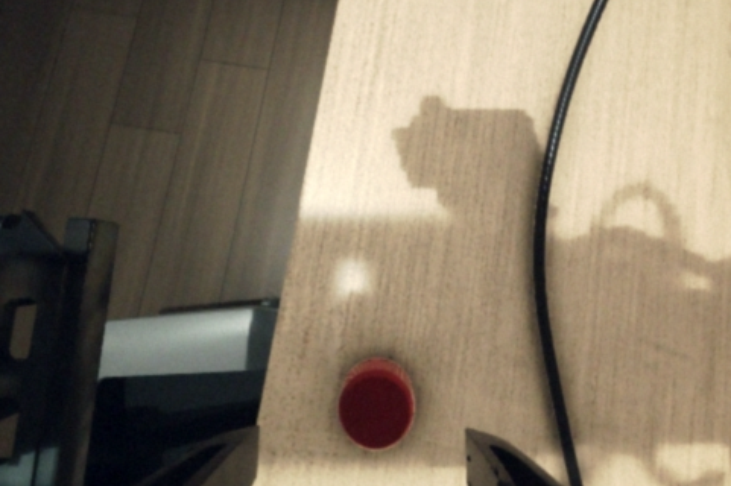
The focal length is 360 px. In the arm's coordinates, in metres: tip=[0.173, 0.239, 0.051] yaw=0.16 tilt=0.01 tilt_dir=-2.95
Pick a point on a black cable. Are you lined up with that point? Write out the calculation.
Black cable: at (538, 222)
Going straight down, the gripper lands at: (376, 353)
Error right in the picture ≈ 0.071 m
Error up in the picture ≈ 0.056 m
Picture right, in the arm's axes = (cos(yaw), sin(yaw)) = (cos(0.16), sin(0.16)) = (0.987, 0.159)
Picture up, in the arm's axes = (-sin(yaw), cos(yaw)) = (-0.159, 0.987)
Move = error right × picture right + error up × picture up = 0.071 × (0.987, 0.159) + 0.056 × (-0.159, 0.987) = (0.061, 0.067) m
Goal = tip + move = (0.173, 0.239) + (0.061, 0.067) = (0.234, 0.306) m
Length of the move = √(0.061² + 0.067²) = 0.091 m
Lined up (within 0.02 m)? 0.091 ≥ 0.02, so no
